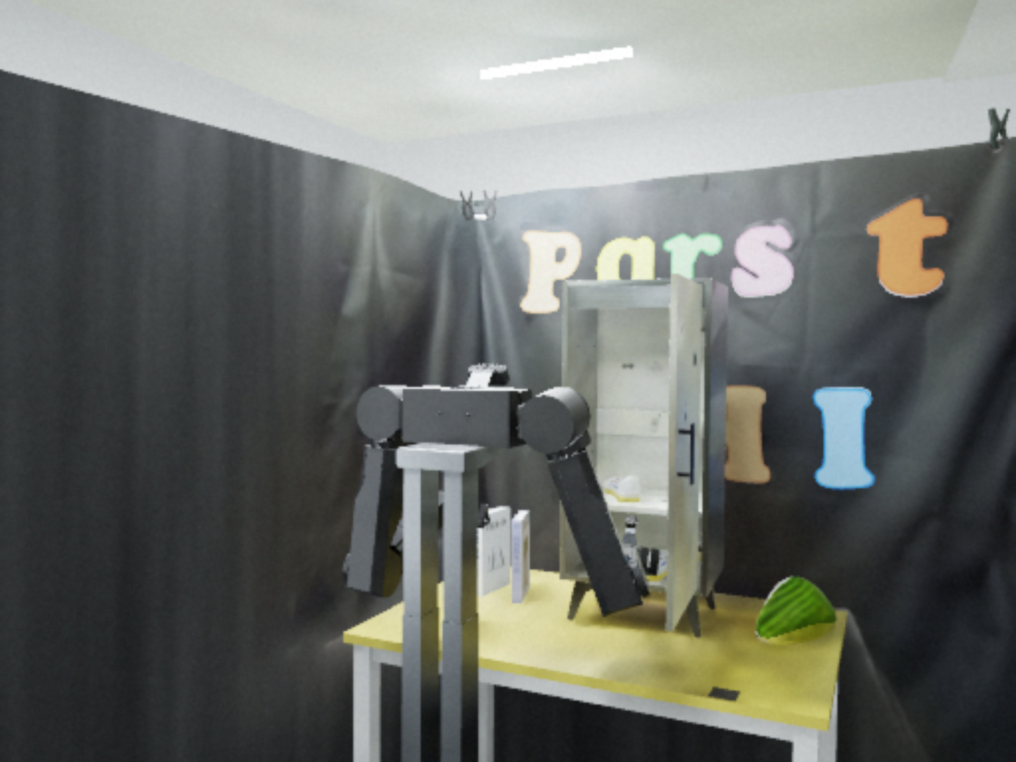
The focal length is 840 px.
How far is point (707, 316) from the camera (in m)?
2.134
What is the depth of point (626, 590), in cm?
166.8
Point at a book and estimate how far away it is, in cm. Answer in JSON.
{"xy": [520, 576], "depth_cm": 248.0}
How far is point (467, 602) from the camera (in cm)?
167.8
